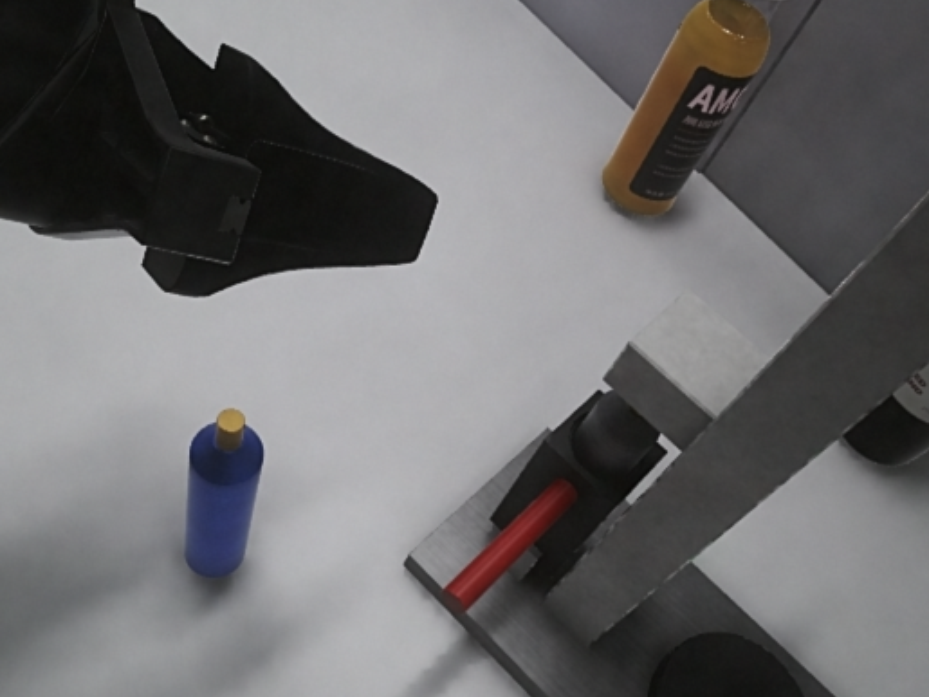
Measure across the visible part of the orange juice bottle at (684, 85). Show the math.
Physical span ≈ 5.3 cm
Opposite edges: (655, 70), (731, 111)
Span in pixels = √((731 - 655)² + (111 - 70)²) = 86 px
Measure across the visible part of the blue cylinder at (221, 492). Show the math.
Physical span ≈ 2.6 cm
Opposite edges: (187, 490), (256, 496)
Span in pixels = √((256 - 187)² + (496 - 490)²) = 69 px
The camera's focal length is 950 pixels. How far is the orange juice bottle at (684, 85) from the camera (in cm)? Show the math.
Distance = focal length · physical span / span in pixels = 950 · 5.3 / 86 = 58.5 cm
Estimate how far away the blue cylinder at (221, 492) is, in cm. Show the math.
Distance = focal length · physical span / span in pixels = 950 · 2.6 / 69 = 35.8 cm
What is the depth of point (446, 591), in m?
0.36
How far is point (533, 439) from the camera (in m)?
0.53
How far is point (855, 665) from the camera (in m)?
0.50
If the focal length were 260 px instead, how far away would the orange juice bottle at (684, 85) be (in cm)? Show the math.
Distance = focal length · physical span / span in pixels = 260 · 5.3 / 86 = 16.0 cm
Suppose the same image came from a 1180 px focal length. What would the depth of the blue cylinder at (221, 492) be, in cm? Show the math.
Distance = focal length · physical span / span in pixels = 1180 · 2.6 / 69 = 44.5 cm
